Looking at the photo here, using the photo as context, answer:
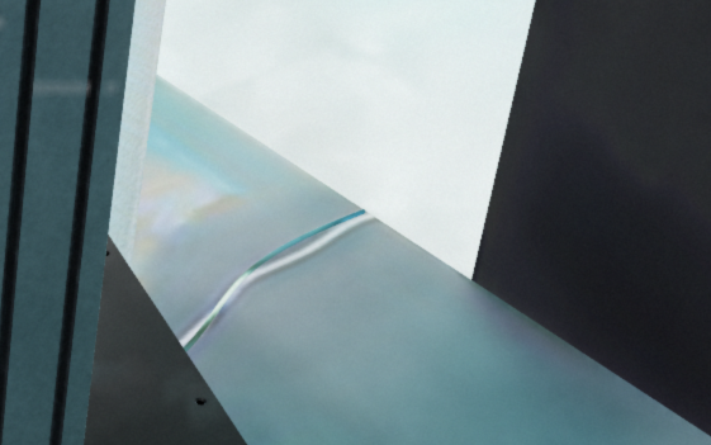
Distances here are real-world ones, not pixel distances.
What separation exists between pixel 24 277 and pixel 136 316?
533 millimetres

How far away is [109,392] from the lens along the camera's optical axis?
1.55 meters

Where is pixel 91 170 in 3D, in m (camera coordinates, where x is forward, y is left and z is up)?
(1.094, 0.153, 0.030)

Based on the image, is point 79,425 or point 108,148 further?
point 79,425

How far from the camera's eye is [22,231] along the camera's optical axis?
109.5cm

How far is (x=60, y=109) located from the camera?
1.06 metres

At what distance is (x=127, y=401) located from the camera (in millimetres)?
1546

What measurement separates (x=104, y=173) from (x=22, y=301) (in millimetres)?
95

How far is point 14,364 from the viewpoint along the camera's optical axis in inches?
45.22

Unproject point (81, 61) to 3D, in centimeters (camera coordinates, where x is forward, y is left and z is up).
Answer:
(104.9, 15.2, 9.0)

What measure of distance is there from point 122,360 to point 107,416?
76 millimetres

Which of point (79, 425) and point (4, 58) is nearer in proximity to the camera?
point (4, 58)

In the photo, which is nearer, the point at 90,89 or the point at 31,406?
the point at 90,89

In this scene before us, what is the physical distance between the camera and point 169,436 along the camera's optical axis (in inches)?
59.74

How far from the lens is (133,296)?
1670 millimetres

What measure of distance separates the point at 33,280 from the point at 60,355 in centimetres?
7.7

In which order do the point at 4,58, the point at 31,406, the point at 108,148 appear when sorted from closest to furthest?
the point at 4,58, the point at 108,148, the point at 31,406

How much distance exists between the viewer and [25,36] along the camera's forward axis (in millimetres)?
1037

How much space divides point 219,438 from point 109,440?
89 millimetres

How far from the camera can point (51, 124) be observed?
106.3 cm

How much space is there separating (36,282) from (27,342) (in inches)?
1.77

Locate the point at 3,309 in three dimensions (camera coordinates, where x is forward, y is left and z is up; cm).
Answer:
(113.7, 21.2, -5.3)

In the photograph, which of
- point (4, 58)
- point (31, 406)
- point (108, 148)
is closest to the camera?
point (4, 58)
